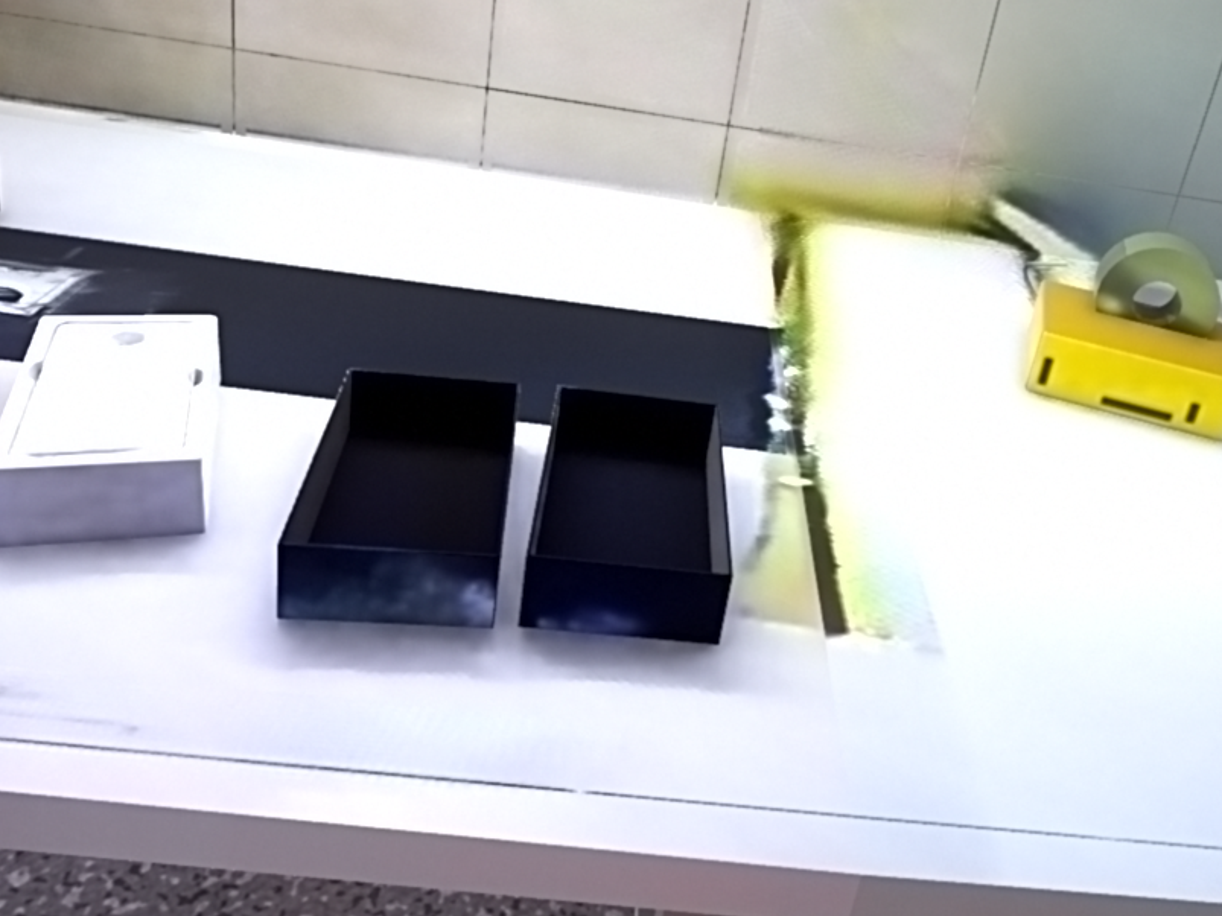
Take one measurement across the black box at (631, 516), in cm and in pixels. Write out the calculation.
Physical size ≈ 10.8 cm
Endpoints: (535, 505), (728, 528)
Apparent size = √((728 - 535)² + (528 - 505)²) = 194 px
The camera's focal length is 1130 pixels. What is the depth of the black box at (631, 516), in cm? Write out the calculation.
Distance = focal length × physical size / apparent size = 1130 × 10.8 / 194 = 62.9 cm
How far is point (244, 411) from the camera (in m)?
0.713
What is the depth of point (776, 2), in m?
1.149
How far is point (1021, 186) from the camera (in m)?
1.241
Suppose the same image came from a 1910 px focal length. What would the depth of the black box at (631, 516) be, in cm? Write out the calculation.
Distance = focal length × physical size / apparent size = 1910 × 10.8 / 194 = 106.3 cm
